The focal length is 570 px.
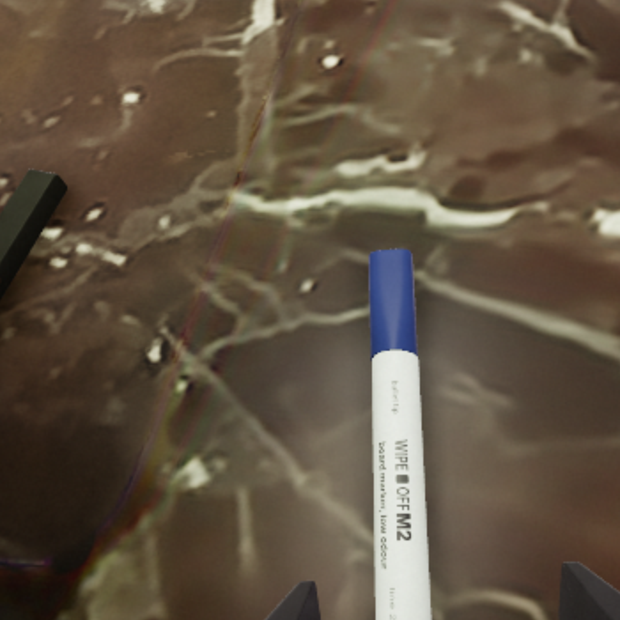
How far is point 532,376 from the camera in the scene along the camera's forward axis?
18.7cm

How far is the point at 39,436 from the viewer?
208 mm

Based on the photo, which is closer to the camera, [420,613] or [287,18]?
[420,613]

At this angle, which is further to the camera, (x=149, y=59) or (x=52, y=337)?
(x=149, y=59)

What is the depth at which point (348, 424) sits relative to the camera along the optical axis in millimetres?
190

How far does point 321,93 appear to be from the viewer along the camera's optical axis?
270 mm

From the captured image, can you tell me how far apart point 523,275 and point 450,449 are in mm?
72

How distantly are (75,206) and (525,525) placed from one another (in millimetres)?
217

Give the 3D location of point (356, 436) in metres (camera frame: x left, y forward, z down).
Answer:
(-0.016, 0.188, 0.043)

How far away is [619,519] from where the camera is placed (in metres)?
0.16

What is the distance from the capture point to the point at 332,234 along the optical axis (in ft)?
0.76

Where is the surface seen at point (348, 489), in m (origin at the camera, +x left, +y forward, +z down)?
(-0.013, 0.179, 0.059)

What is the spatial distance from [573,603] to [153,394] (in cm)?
15.8

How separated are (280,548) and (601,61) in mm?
243

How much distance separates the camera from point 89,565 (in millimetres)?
182

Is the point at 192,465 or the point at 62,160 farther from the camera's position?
the point at 62,160

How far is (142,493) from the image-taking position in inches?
7.53

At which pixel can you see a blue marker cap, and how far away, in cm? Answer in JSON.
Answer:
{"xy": [390, 310], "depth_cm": 19.1}
